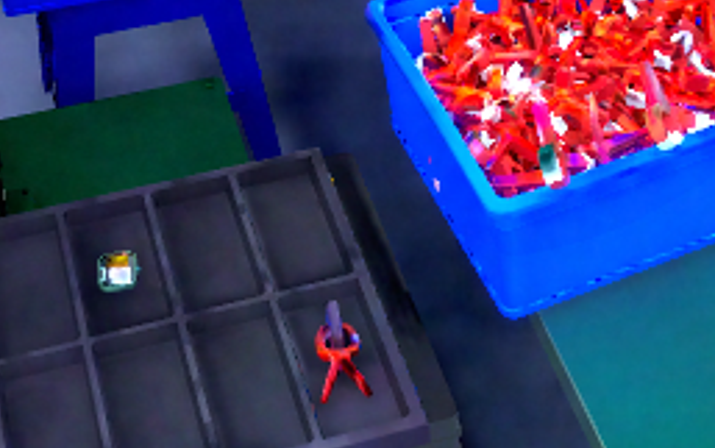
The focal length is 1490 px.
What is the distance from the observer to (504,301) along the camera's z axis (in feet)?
4.286

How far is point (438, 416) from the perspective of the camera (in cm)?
146.1

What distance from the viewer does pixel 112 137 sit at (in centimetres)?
219.7

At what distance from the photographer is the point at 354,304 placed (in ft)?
5.097

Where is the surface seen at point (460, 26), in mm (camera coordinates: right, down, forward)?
(97, -187, 1409)

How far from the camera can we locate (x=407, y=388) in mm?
1449

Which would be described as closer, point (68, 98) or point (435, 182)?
point (435, 182)

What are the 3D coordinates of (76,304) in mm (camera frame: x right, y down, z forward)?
(-285, 82, 1543)

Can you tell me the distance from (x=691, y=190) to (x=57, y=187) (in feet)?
3.626

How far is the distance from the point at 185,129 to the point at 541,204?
42.53 inches

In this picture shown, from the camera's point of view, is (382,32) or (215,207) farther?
(215,207)

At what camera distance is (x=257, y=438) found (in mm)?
1441

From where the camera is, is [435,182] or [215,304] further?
[215,304]

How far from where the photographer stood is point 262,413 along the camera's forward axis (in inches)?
57.55

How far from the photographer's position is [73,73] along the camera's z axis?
229.0 cm

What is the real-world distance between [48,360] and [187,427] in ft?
0.532

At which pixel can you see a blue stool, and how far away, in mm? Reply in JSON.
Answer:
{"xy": [76, 37], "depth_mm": 2253}

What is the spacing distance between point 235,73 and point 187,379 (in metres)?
0.960
